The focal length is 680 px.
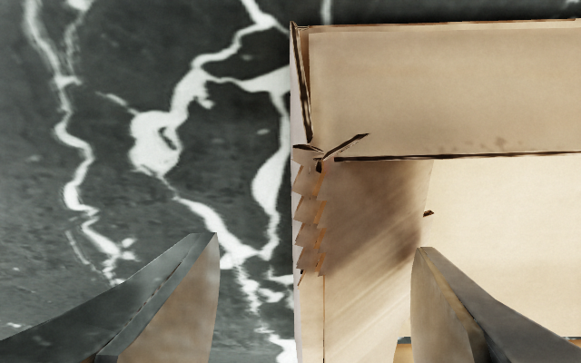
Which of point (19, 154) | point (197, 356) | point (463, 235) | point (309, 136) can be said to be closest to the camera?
point (309, 136)

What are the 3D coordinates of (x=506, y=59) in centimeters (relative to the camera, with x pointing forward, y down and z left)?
(11.7, -2.1, -3.7)

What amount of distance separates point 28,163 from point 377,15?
3.41 inches

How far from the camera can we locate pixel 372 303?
156 millimetres

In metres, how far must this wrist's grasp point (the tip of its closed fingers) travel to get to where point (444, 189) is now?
0.037

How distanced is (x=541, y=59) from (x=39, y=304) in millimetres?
160

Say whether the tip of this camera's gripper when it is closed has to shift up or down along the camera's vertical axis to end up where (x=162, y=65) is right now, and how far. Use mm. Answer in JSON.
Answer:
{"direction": "up", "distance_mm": 34}

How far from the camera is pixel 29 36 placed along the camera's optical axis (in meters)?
0.128

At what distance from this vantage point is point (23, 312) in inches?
8.20

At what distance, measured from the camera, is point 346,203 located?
0.117 m

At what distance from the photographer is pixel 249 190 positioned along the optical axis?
16.5 cm

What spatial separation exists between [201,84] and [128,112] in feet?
0.059

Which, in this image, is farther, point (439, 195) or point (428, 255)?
point (439, 195)

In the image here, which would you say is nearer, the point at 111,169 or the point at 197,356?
the point at 197,356

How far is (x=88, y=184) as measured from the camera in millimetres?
162

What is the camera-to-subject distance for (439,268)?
12.6cm

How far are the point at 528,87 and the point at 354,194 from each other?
0.034m

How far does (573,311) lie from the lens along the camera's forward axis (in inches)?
8.15

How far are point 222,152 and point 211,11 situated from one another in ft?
0.126

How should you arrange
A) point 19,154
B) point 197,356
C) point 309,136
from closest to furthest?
point 309,136 → point 197,356 → point 19,154

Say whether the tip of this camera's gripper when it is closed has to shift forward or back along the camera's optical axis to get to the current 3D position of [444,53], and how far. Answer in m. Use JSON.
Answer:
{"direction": "back", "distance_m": 0.024}

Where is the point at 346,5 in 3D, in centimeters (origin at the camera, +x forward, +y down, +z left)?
(12.4, -3.2, -1.0)

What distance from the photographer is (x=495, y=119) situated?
109 millimetres

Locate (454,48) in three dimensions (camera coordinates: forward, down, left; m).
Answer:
(0.119, -0.023, -0.029)

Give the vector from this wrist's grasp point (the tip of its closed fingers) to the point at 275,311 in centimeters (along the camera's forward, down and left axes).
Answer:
(6.9, 3.0, 0.9)

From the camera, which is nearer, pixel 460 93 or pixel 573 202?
pixel 460 93

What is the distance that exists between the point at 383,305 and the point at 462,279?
0.046 metres
